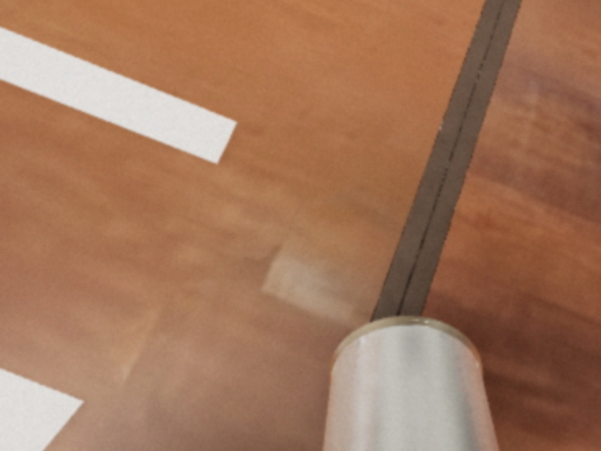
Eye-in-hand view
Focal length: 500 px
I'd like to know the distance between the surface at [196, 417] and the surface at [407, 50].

22.1 cm

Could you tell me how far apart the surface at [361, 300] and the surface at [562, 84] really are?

18.2 cm

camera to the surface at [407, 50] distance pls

28.7 cm

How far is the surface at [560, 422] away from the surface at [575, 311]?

5.4 cm

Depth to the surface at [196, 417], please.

22.4 cm

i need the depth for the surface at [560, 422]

22.4 cm

